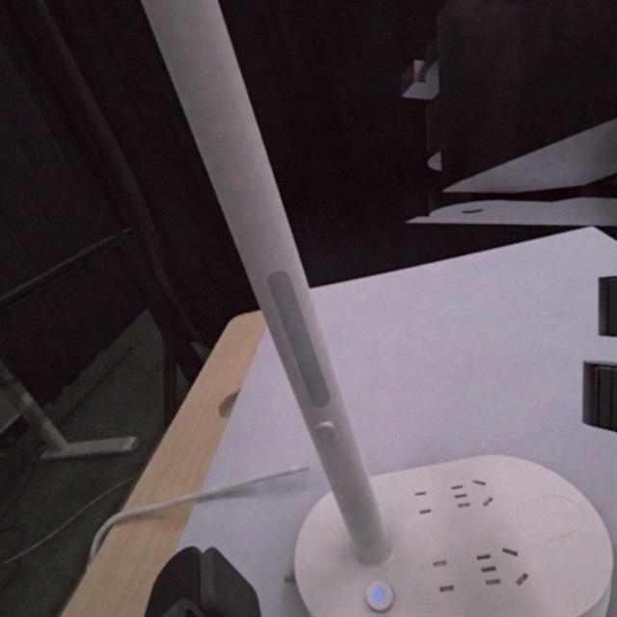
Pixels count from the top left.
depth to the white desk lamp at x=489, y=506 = 233 mm
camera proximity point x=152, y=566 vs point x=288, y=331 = point x=288, y=331
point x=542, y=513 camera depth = 222 mm
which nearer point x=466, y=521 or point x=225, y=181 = point x=225, y=181
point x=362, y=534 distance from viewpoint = 211 mm
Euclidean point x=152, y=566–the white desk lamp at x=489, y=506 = 270 mm
